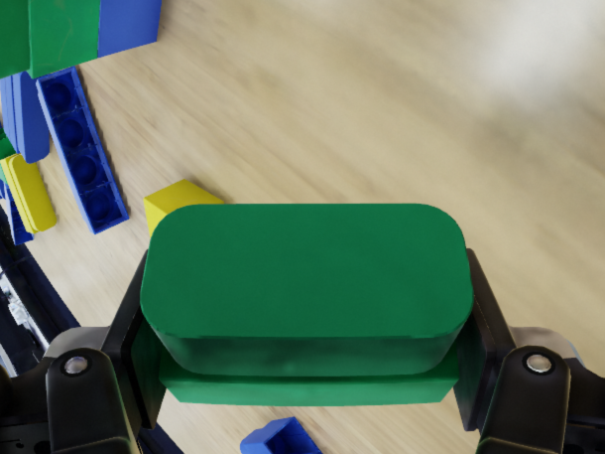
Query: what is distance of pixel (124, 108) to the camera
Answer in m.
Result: 0.334
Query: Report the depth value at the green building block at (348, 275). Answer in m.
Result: 0.092
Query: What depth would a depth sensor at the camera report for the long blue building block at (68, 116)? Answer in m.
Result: 0.376
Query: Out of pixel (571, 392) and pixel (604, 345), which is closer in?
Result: pixel (571, 392)
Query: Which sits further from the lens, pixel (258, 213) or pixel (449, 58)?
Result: pixel (449, 58)
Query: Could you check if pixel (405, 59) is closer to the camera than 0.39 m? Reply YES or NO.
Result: YES
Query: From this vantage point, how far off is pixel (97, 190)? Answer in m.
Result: 0.395
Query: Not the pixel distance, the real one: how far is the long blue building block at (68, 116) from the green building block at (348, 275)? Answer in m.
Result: 0.355
